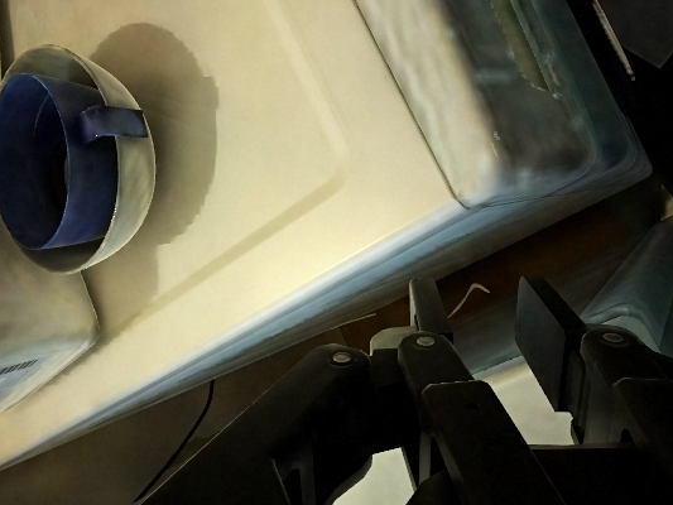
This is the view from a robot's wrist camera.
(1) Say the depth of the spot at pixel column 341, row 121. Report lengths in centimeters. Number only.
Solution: 29.1
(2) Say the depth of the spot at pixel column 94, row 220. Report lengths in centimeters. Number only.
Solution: 33.6
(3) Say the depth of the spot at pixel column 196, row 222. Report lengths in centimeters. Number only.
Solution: 36.2
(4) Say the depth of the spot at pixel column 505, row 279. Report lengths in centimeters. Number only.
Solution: 129.6
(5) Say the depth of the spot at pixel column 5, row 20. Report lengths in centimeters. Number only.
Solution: 45.1
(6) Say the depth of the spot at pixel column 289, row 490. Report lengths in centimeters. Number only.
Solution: 10.0
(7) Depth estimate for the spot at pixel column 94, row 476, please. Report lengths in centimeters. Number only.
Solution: 98.2
